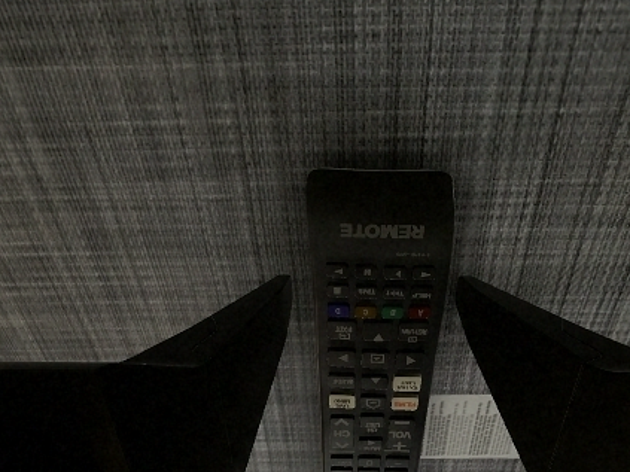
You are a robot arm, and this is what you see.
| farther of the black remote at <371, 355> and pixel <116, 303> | Pixel <116, 303>. |
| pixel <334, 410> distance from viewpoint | 122 mm. |
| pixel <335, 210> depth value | 89 mm. |
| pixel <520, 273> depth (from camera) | 110 mm. |
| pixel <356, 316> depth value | 100 mm. |
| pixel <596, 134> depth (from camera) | 88 mm. |
